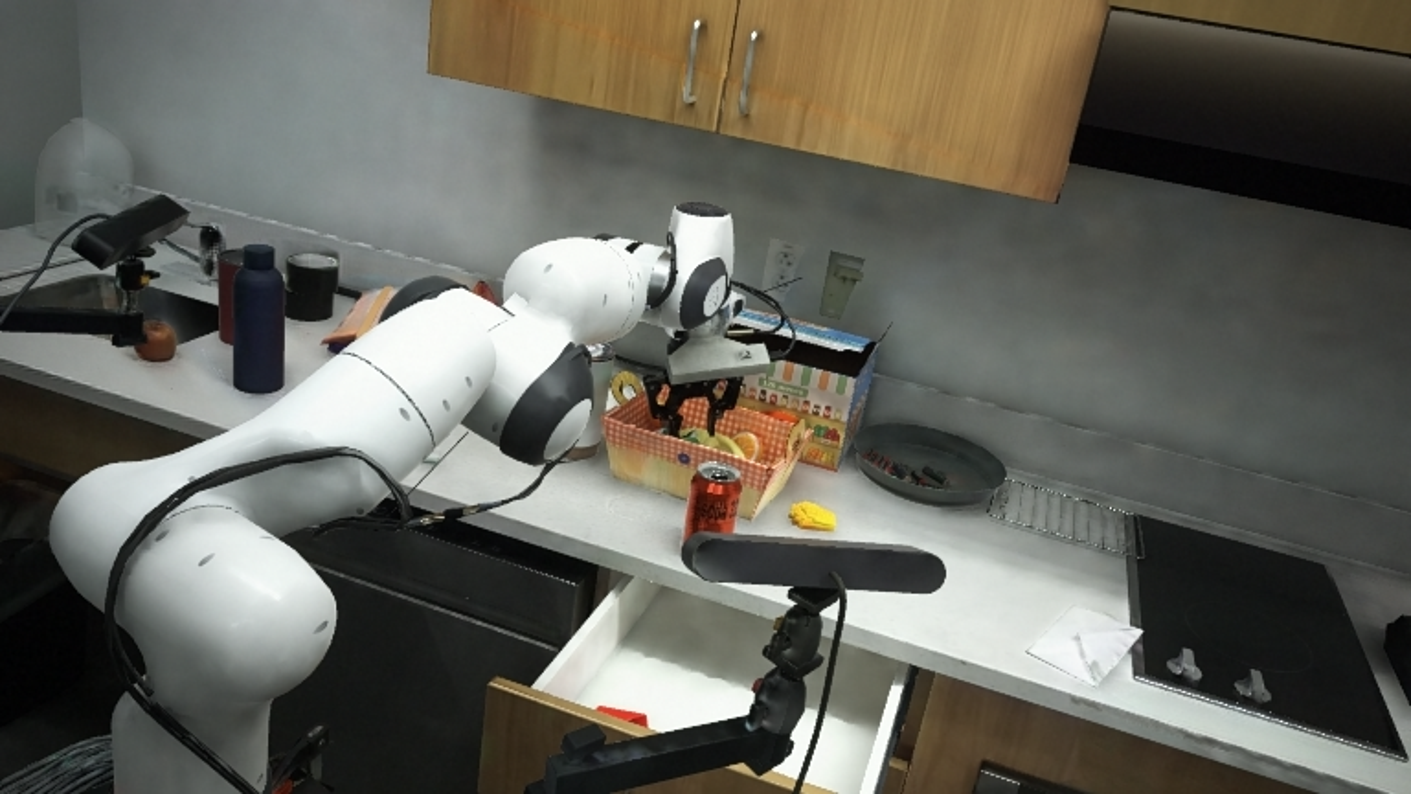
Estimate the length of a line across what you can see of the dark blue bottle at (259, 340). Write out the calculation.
True size ≈ 18.8 cm
Edges: (259, 270), (259, 392)
Size in the image = 392 - 270 = 122 px
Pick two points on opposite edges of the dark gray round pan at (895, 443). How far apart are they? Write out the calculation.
True size ≈ 23.6 cm
Edges: (854, 448), (1001, 484)
Size in the image = √((1001 - 854)² + (484 - 448)²) = 151 px
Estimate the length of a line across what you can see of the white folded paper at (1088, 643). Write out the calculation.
True size ≈ 9.3 cm
Edges: (1051, 625), (1120, 659)
Size in the image = √((1120 - 1051)² + (659 - 625)²) = 77 px
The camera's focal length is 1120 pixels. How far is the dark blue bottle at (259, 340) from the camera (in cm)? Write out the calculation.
Distance = focal length · true size / size in the image = 1120 · 18.8 / 122 = 172.6 cm
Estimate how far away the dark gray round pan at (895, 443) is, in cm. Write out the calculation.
Distance = focal length · true size / size in the image = 1120 · 23.6 / 151 = 175.0 cm
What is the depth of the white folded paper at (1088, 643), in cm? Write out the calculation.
Distance = focal length · true size / size in the image = 1120 · 9.3 / 77 = 135.3 cm
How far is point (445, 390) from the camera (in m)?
0.898
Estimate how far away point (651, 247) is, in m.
1.379
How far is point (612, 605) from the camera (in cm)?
144.2
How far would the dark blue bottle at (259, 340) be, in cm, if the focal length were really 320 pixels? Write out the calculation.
Distance = focal length · true size / size in the image = 320 · 18.8 / 122 = 49.3 cm
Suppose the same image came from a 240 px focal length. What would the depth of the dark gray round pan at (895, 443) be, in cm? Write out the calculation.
Distance = focal length · true size / size in the image = 240 · 23.6 / 151 = 37.5 cm
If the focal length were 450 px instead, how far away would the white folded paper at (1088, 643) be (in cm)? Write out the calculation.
Distance = focal length · true size / size in the image = 450 · 9.3 / 77 = 54.4 cm
